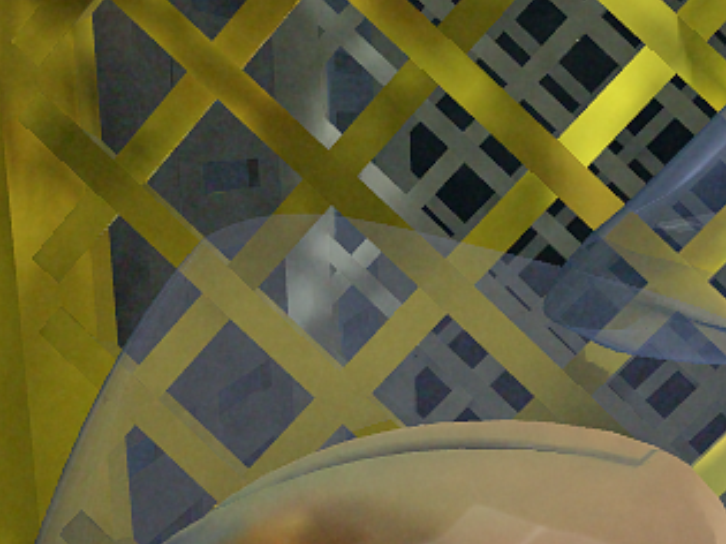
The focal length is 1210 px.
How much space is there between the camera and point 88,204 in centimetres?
16.3

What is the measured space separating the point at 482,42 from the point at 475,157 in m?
0.027

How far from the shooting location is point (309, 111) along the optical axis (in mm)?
295

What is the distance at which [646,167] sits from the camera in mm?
406

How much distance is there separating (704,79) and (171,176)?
113mm

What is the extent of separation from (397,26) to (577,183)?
0.030 meters

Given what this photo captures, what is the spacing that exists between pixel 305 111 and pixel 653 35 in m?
0.157

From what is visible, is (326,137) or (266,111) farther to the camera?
(326,137)

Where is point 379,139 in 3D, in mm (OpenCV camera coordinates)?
(2, -17, 155)

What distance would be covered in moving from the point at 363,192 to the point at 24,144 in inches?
1.85

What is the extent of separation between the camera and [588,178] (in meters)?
0.150

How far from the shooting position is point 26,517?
0.550 feet

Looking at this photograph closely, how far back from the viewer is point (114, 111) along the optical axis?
8.45 inches

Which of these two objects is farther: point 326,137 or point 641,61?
point 326,137

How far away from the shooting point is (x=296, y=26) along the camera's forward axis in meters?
0.293

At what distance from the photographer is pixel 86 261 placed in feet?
0.540

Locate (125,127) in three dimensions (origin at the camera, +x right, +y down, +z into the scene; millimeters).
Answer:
(-42, -25, 215)

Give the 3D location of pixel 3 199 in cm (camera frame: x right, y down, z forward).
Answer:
(-4.9, -1.0, 16.4)

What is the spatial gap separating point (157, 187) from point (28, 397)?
6.3 centimetres

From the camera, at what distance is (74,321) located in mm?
165
